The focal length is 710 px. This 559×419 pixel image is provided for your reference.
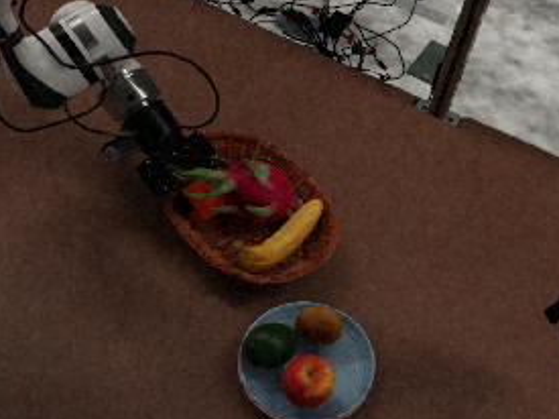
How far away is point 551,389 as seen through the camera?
108.2 centimetres

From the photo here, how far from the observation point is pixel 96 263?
116.2cm

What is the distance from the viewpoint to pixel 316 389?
96.6 centimetres

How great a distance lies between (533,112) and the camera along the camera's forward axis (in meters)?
1.584

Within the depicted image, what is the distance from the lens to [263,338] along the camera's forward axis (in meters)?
1.004

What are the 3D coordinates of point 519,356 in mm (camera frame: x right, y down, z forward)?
(396, 243, 1119)

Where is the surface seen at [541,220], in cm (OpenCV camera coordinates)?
(51.7, 2.2, 134.0)

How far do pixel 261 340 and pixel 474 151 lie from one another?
69.8 centimetres

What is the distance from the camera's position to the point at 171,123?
1.176 meters

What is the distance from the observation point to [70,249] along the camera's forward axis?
1.175m

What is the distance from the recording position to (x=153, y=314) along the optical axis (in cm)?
110.8

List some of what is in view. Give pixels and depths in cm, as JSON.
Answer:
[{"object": "green avocado", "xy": [277, 346], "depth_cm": 100.2}, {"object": "yellow banana", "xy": [301, 222], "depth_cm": 117.8}, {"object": "pink dragon fruit", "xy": [244, 192], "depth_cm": 116.9}]
